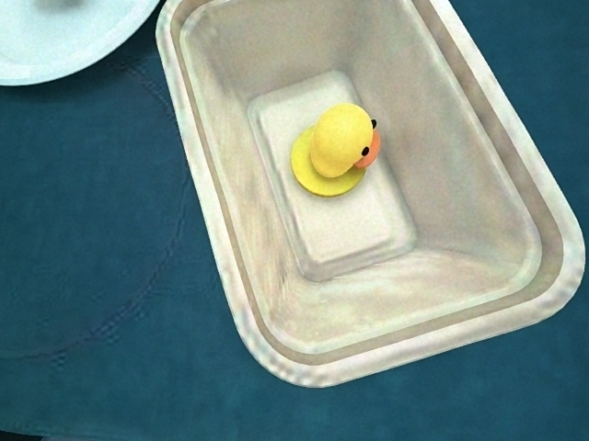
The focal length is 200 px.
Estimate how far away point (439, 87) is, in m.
0.088
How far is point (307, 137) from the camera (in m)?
0.125
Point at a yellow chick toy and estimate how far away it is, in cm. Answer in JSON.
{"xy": [351, 129], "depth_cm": 8.8}
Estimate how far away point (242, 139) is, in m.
0.117
